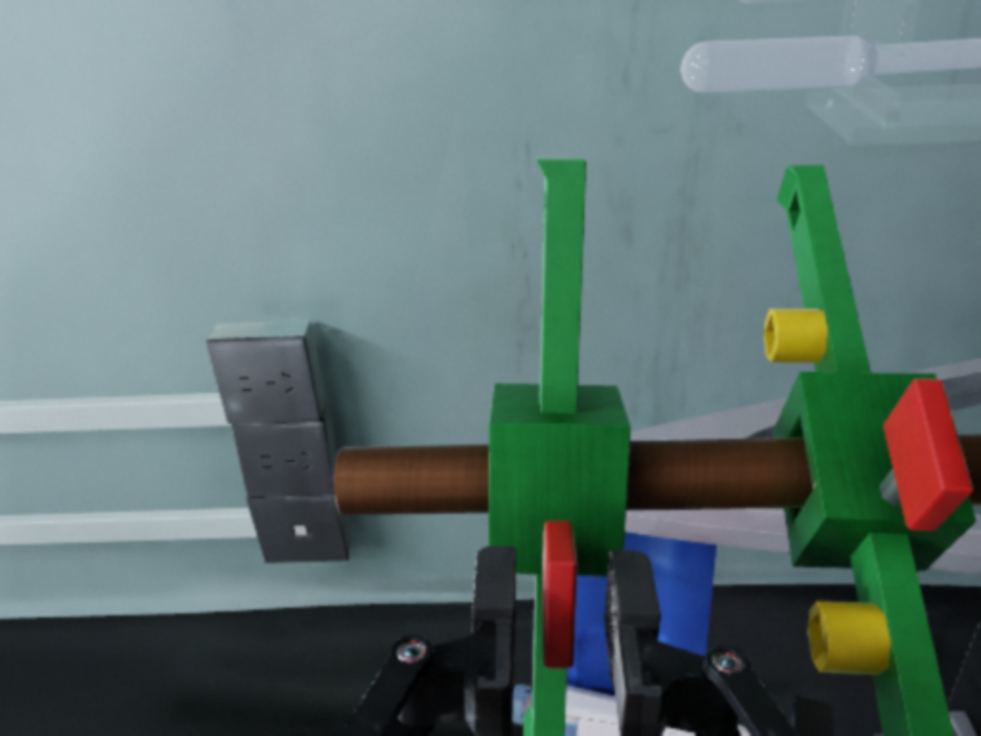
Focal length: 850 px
1. to point at the green block located at column 865, row 501 how must the gripper move in left right and up down
Give it in centimetres.
right 6.2 / up 1.5
2. How far must I translate sideways so my jaws align with the clear dropper stand located at column 844, row 108 in centimetres?
right 8.6
3. Please tell me how far I should go up or down in the tool frame to center on the large dropper located at column 704, row 69. Give it in centimetres.
up 8.4
4. In order to align with the large dropper located at column 704, row 69, should the arm translate left or right?
right
5. Give the vertical distance between the gripper's pointing direction and the clear dropper stand located at column 844, row 108 in the hand-mounted camera view. Give it in centimetres.
up 7.2
6. Give the along-axis distance from the fingertip plane to the clear dropper stand located at column 844, row 108. Give it in centimetres. Number only.
13.2
